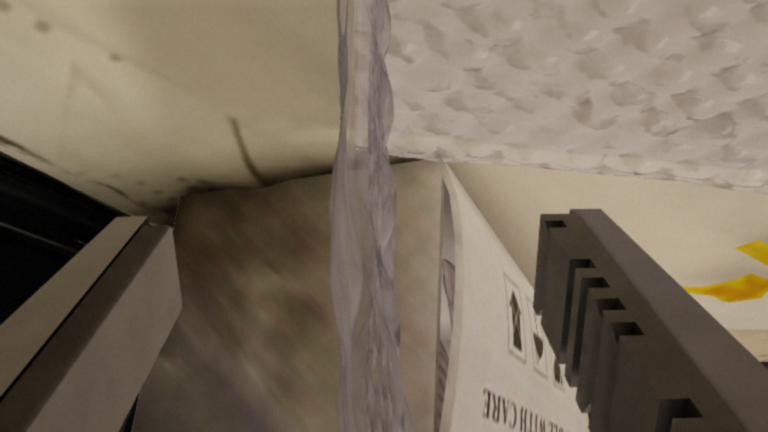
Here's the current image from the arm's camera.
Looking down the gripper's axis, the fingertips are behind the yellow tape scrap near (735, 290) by 14.0cm.
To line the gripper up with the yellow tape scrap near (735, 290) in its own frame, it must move 7.9cm down.
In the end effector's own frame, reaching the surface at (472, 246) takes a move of 2.8cm to the right, 3.9cm down and 9.2cm forward.
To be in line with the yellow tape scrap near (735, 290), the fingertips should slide 13.1cm to the right.
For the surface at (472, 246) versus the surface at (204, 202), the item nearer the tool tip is the surface at (472, 246).
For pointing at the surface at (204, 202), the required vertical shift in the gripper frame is down.
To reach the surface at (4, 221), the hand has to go left.
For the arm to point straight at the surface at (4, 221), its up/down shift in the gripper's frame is 5.1cm down.
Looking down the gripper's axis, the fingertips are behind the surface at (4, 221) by 14.1cm.
